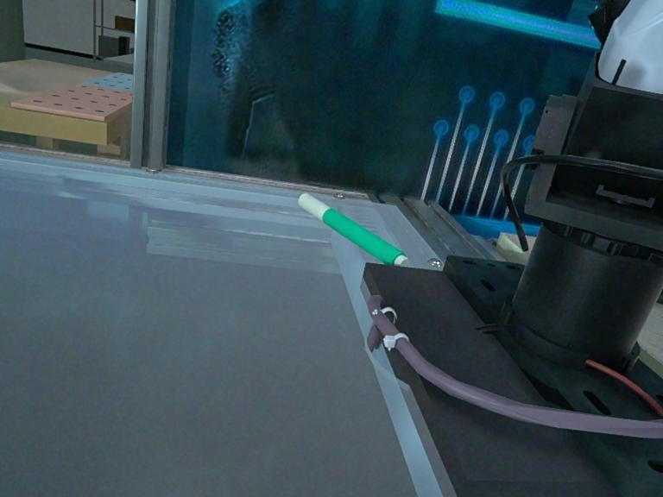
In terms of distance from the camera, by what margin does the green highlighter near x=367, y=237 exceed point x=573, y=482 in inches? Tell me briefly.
8 in more distance.
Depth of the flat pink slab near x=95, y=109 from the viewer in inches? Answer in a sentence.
I'd estimate 20 in.
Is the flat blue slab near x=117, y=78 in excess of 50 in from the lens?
no
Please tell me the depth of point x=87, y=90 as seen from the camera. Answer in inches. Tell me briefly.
About 24 in from the camera.
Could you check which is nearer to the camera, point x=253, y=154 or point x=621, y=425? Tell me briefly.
Point x=621, y=425.
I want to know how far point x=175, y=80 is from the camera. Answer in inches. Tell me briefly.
Around 19 in.
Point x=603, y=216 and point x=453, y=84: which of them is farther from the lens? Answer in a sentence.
That would be point x=453, y=84.
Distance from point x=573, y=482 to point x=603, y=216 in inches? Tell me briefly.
About 5 in apart.
